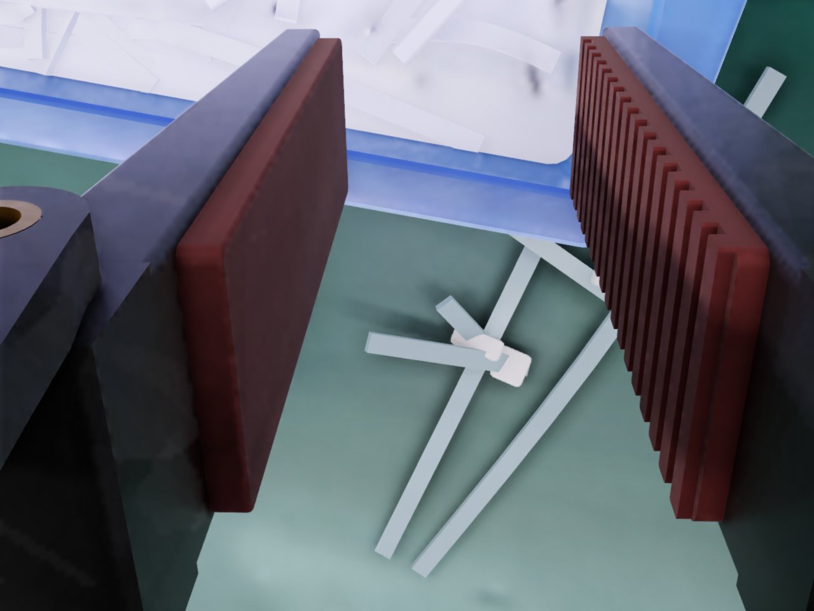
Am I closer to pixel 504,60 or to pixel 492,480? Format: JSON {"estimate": "pixel 504,60"}
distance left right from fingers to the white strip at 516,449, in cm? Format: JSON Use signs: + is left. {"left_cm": -1.8}
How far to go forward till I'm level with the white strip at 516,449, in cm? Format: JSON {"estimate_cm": 7.5}
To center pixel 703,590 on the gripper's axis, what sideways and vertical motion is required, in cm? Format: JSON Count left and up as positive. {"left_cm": -6.9, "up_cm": -14.5}
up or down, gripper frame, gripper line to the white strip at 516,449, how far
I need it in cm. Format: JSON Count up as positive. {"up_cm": -10.7}
